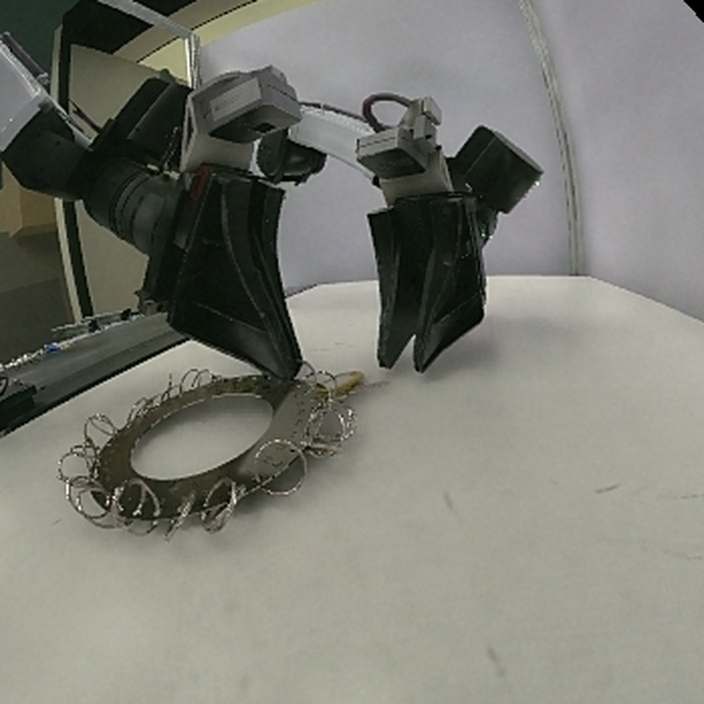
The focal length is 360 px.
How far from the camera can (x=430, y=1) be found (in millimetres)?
686

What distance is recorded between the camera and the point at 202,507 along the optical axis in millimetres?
123

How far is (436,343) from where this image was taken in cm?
25.8

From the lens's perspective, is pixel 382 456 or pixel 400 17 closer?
pixel 382 456

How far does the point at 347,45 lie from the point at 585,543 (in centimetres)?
118.9

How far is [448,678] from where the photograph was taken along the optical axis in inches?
2.36

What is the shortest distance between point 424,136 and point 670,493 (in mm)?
247

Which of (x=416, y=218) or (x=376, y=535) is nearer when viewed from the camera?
(x=376, y=535)

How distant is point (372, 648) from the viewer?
7.2cm

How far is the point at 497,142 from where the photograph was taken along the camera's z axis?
0.865ft

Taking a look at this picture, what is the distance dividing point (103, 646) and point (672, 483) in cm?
21.9

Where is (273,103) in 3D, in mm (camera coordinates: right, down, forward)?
(-35, -122, 146)

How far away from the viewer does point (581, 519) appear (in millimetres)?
104

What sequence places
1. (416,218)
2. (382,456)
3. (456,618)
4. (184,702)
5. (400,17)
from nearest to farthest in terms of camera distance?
(184,702) < (456,618) < (382,456) < (416,218) < (400,17)

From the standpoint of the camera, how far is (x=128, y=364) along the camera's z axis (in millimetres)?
405

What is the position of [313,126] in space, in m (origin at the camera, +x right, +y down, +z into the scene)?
(-0.043, -0.300, 0.415)

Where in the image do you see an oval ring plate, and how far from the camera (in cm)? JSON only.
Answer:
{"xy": [115, 464], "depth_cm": 15.9}

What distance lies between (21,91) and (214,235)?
23.1cm
